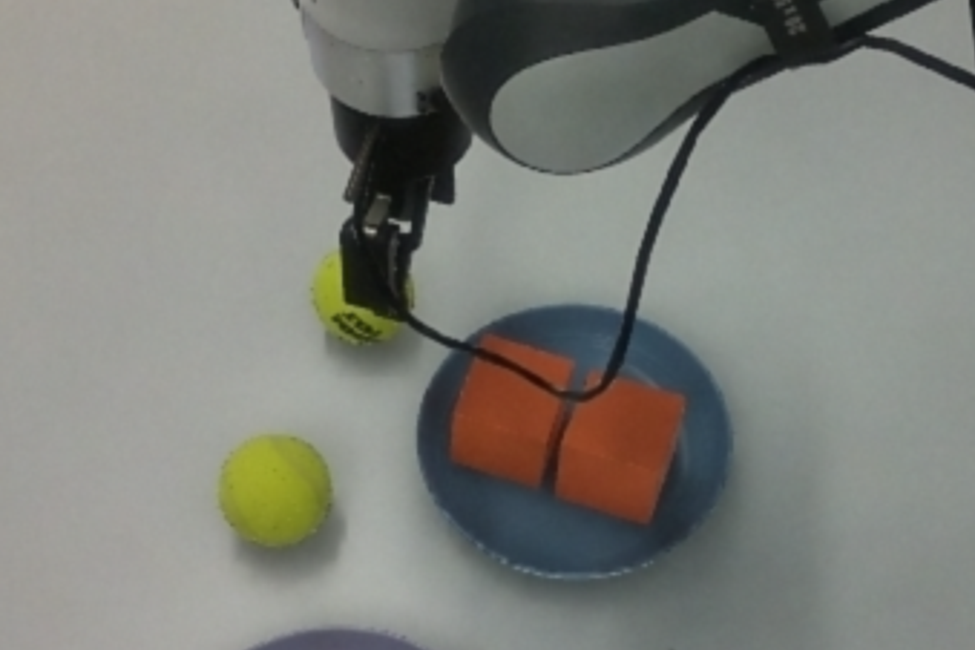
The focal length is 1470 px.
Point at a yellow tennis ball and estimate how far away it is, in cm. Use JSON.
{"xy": [286, 501], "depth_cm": 86.4}
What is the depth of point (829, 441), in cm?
96.8
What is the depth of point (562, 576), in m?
0.878
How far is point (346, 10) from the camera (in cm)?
67.3
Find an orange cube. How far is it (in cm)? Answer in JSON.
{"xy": [625, 418], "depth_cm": 89.2}
